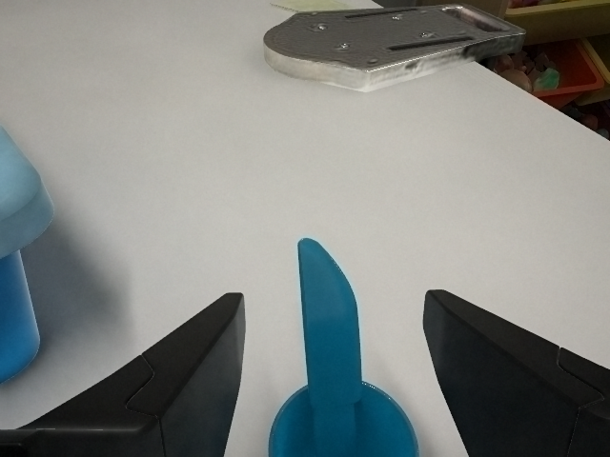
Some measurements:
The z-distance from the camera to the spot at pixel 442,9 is 0.550 m.
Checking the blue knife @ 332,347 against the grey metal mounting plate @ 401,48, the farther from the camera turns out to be the grey metal mounting plate.
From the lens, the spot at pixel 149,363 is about 0.070 m away.
